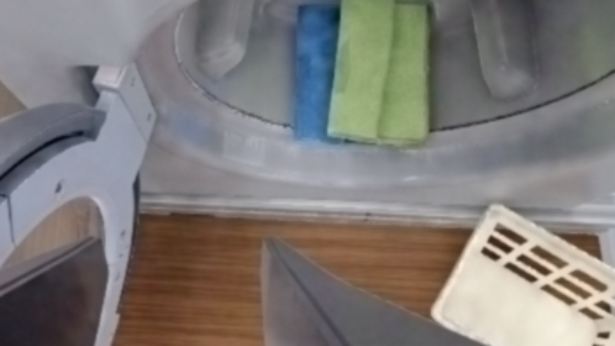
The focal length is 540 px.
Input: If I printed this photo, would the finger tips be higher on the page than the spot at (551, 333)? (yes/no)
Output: Yes
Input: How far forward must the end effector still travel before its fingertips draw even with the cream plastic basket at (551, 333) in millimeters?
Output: 160 mm
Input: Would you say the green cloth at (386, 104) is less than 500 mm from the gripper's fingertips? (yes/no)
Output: Yes
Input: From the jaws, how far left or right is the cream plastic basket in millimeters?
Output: 266 mm to the right
